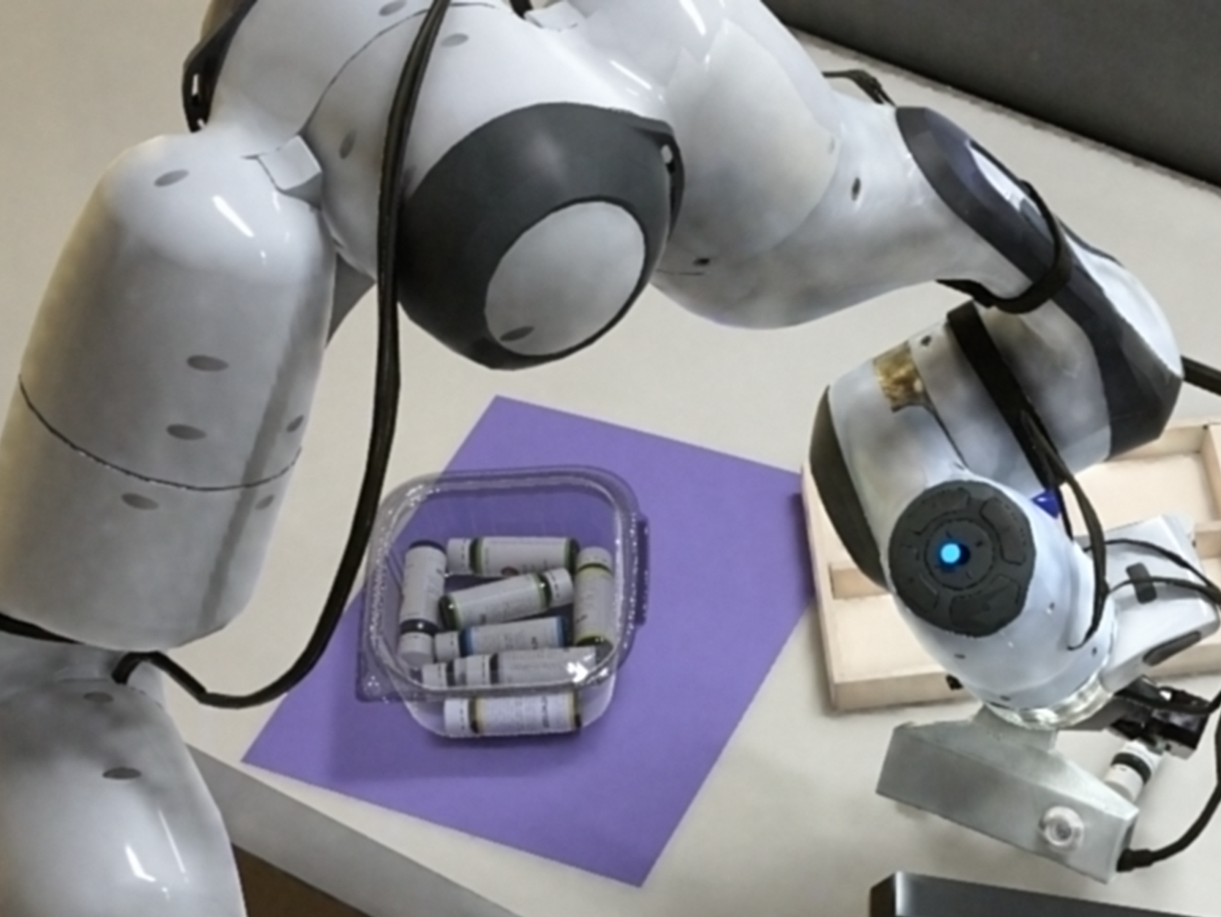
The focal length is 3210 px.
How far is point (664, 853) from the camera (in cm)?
181.9
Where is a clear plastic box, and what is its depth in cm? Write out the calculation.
Location: (508, 559)
Edge pixels: (361, 600), (647, 600)
Size in pixels = 647 − 361 = 286 px
Actual size ≈ 16.7 cm
Depth = focal length × actual size ÷ size in pixels = 3210 × 16.7 ÷ 286 = 187.4 cm
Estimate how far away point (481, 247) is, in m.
1.148
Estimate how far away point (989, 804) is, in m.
1.622
